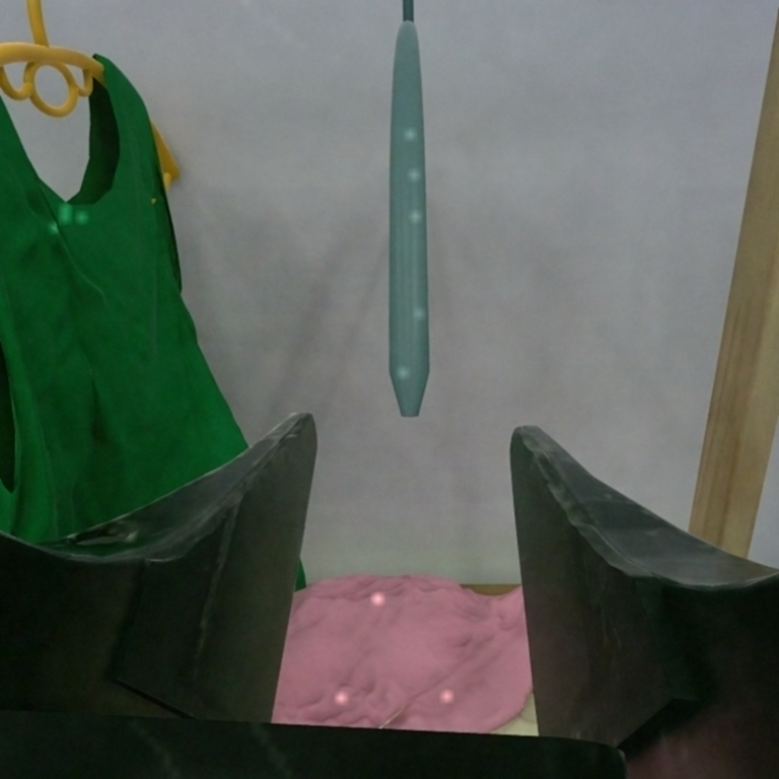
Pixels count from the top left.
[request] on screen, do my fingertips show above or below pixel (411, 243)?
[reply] below
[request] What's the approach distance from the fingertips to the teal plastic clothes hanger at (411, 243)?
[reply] 7.3 cm
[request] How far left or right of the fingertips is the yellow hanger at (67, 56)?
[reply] 19.2 cm left
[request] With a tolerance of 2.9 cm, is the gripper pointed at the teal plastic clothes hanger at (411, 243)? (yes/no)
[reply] yes
